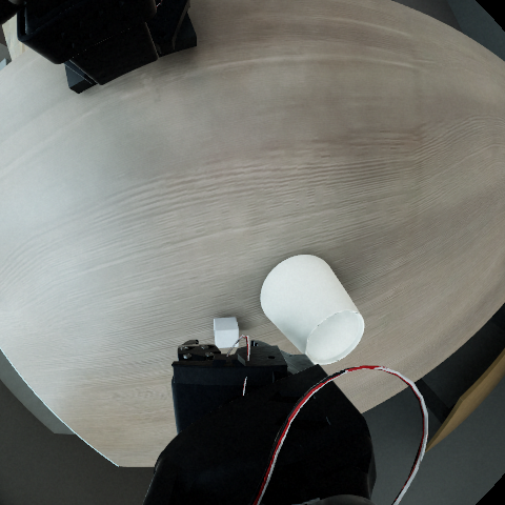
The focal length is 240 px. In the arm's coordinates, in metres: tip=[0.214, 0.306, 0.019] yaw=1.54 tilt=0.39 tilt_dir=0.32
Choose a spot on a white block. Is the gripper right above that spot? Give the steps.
White block: pixel (225, 335)
Where the gripper would land: (228, 337)
Error right in the picture: about -0.003 m
Error up in the picture: about 0.002 m
Picture right, in the arm's axes = (cos(yaw), sin(yaw)) = (cos(1.54), sin(1.54)) = (0.031, 1.000)
Picture up, in the arm's axes = (-sin(yaw), cos(yaw)) = (-1.000, 0.031)
Move = error right * picture right + error up * picture up = -0.003 * (0.031, 1.000) + 0.002 * (-1.000, 0.031) = (-0.002, -0.003) m
New position = tip + move = (0.214, 0.306) + (-0.002, -0.003) = (0.212, 0.303) m
Length of the move = sqrt((-0.002)^2 + (-0.003)^2) = 0.004 m
Lined up (within 0.02 m)? 0.004 < 0.02, so yes
